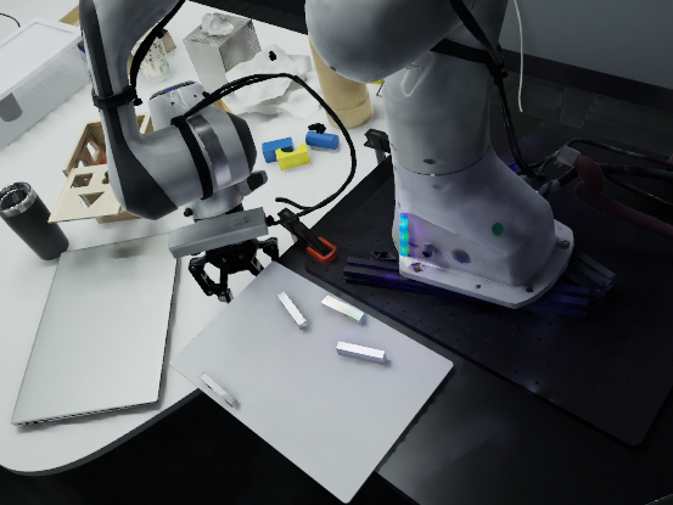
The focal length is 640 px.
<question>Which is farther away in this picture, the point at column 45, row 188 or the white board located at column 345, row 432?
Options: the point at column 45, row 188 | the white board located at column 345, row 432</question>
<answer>the point at column 45, row 188</answer>
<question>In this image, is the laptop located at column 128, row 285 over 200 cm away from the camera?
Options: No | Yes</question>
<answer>No</answer>
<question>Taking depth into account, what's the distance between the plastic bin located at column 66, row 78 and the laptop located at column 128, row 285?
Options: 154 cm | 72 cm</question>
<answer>72 cm</answer>
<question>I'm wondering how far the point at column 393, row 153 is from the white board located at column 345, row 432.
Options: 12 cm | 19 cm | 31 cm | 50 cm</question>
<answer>31 cm</answer>
